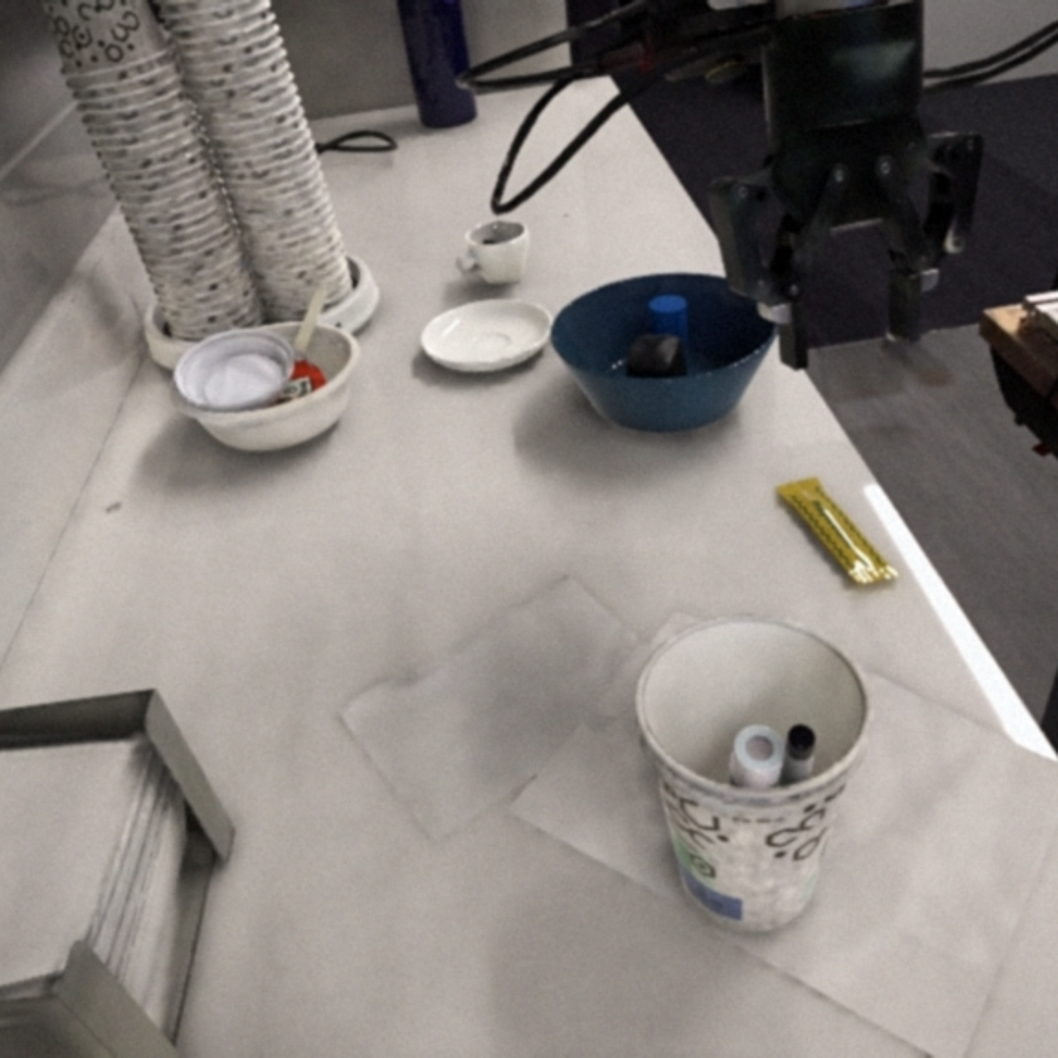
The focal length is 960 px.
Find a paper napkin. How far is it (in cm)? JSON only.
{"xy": [526, 711], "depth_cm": 53.4}
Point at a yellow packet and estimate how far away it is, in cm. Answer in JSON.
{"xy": [842, 531], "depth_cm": 61.2}
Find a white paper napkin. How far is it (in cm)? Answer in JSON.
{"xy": [946, 844], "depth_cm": 44.3}
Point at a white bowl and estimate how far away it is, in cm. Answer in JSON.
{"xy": [326, 348], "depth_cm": 83.0}
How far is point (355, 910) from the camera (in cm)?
45.3
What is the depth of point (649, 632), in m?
0.574
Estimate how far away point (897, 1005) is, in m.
0.392
